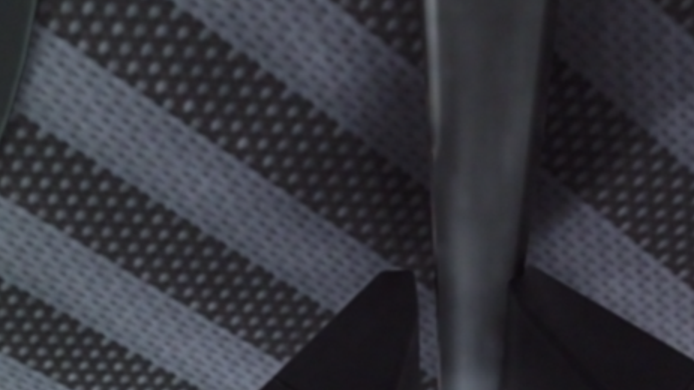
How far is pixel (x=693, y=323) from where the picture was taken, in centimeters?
12.2 cm
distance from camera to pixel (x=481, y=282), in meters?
0.103 m
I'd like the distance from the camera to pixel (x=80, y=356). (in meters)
0.127 m
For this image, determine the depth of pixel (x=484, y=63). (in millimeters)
92 mm
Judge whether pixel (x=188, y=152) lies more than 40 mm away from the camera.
yes
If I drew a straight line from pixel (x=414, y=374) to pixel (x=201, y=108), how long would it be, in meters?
0.040 m
